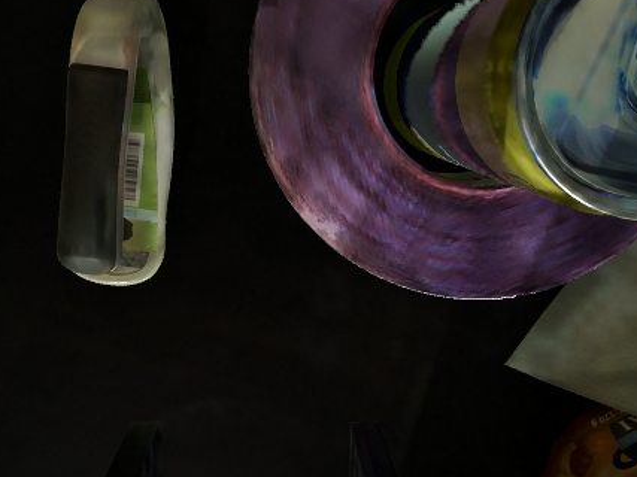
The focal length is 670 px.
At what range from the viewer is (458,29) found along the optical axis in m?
0.161

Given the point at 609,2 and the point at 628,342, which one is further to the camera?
the point at 628,342

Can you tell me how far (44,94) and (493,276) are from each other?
0.598ft

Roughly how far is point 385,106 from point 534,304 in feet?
0.342

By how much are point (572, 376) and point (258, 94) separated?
17.7 cm

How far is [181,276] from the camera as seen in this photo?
0.274 metres

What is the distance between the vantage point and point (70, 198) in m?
0.199

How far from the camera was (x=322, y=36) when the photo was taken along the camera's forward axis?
21.3 cm

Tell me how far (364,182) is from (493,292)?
0.059 m

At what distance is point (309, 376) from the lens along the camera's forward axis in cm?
28.7

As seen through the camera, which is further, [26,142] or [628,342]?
[628,342]

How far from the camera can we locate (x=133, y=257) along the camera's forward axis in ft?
0.797

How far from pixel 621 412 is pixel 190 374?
179 millimetres

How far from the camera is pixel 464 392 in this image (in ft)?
0.961

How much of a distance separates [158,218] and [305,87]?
0.072 m

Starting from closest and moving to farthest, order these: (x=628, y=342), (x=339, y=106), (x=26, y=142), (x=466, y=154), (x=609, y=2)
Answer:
(x=609, y=2) < (x=466, y=154) < (x=339, y=106) < (x=26, y=142) < (x=628, y=342)

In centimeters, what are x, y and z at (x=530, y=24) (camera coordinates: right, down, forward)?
(3.7, -3.7, 11.9)

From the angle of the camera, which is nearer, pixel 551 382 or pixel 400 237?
pixel 400 237

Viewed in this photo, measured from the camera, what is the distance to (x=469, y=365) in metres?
0.290

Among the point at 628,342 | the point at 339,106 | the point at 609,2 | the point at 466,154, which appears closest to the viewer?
the point at 609,2

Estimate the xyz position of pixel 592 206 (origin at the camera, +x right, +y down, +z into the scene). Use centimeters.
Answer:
(5.0, -0.6, 12.6)

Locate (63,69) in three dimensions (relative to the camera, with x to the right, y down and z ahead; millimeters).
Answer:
(-99, -66, 254)

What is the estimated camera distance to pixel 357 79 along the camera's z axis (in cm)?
21.6
